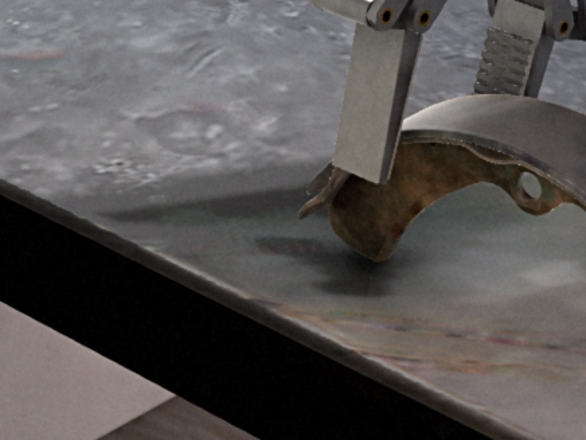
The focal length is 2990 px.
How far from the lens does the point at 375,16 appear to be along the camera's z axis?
1.028 metres

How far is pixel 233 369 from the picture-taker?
111.7cm

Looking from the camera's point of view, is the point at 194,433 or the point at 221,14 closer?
the point at 221,14

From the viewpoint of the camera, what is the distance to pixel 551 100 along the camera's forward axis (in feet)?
4.109

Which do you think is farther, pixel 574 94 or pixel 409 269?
pixel 574 94

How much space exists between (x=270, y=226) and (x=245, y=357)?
0.266 feet

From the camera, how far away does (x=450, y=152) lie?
3.580 feet

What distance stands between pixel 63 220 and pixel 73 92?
0.122 metres

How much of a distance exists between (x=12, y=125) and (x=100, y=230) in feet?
0.353

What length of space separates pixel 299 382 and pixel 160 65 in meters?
0.256

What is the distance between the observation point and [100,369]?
6.528ft

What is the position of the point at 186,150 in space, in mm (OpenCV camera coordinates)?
(-44, -29, 1233)

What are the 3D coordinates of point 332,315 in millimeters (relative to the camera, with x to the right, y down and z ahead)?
(15, 35, 1111)

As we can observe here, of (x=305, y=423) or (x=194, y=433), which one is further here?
(x=194, y=433)

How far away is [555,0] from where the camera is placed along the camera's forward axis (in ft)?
3.597

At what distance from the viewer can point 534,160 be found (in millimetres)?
1038

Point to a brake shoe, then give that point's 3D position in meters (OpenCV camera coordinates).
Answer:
(508,136), at (0.076, -0.029, 1.052)

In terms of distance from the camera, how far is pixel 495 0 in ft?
3.668
